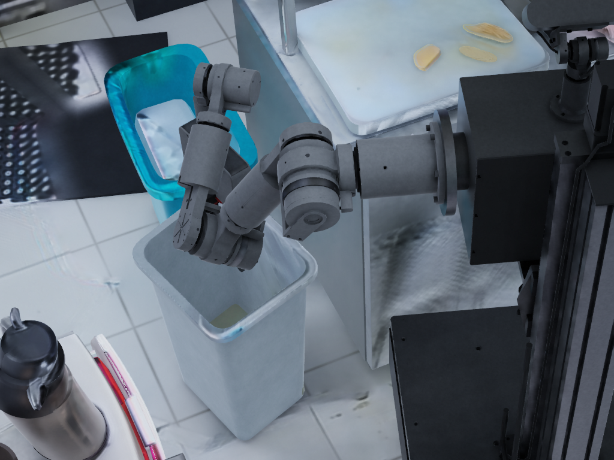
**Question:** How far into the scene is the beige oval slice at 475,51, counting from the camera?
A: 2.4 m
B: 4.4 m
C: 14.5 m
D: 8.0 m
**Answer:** A

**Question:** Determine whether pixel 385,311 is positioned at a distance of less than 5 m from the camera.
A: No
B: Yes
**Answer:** B

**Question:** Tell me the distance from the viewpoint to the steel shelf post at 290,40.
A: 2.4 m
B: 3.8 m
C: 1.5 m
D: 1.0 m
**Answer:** A

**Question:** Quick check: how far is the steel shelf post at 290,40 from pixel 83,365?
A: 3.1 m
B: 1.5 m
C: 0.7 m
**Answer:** C

